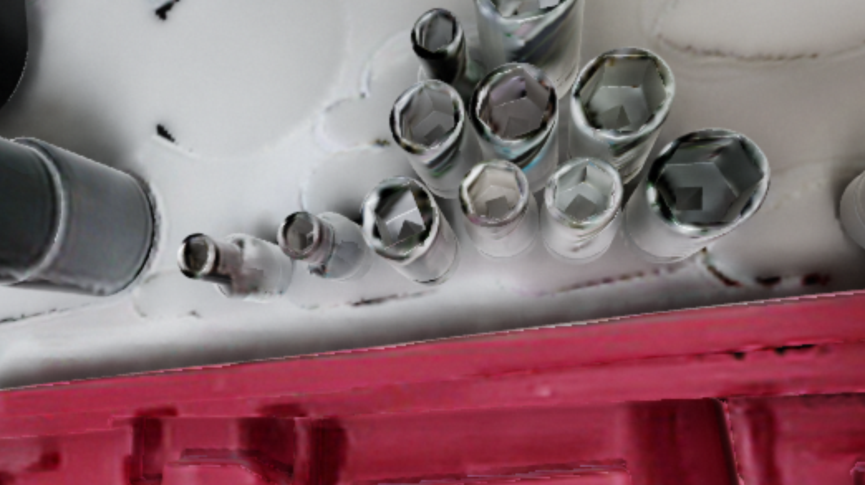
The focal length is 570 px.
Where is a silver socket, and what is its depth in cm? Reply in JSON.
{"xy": [617, 121], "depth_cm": 8.7}
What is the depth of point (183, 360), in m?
0.12
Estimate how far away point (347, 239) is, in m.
0.09
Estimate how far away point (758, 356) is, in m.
0.07
